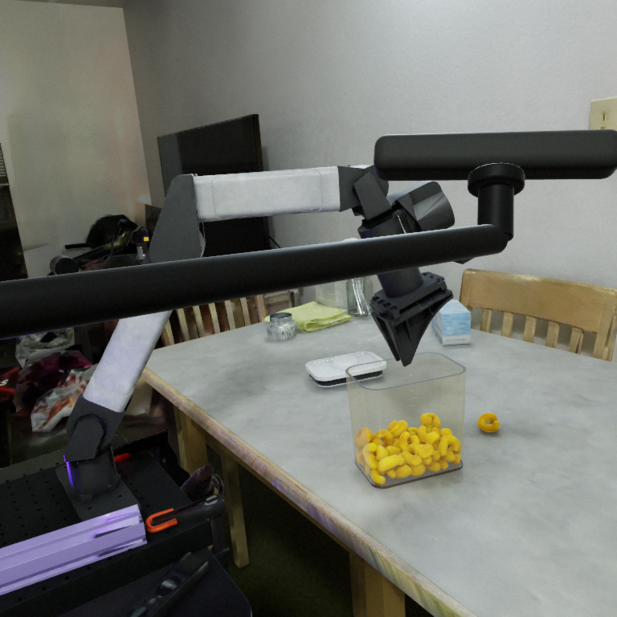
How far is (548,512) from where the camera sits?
68.2 centimetres

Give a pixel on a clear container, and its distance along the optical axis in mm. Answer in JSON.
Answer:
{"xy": [391, 447], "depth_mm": 741}

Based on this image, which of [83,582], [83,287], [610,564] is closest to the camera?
[83,287]

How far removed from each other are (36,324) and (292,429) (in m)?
0.779

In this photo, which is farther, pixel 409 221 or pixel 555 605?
pixel 409 221

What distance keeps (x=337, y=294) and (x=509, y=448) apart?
886 mm

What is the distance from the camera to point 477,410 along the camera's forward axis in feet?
3.174

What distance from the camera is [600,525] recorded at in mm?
652

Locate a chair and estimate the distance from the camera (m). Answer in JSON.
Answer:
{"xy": [570, 301], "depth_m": 1.256}

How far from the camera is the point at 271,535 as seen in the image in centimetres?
184.5

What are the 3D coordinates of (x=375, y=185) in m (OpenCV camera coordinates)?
(0.085, -0.155, 0.686)

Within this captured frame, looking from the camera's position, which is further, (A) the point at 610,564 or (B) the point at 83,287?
(A) the point at 610,564

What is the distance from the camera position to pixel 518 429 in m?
0.892

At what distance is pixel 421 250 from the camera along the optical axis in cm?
33.0

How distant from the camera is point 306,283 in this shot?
285 millimetres

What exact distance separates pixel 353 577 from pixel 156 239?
116.0 cm

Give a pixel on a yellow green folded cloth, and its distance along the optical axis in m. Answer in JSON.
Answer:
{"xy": [311, 320], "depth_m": 1.517}

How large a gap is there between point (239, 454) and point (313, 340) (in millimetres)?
549

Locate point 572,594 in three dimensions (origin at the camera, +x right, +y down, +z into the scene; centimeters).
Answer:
(26.9, 29.2, 55.5)

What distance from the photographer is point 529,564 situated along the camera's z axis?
60.0 cm
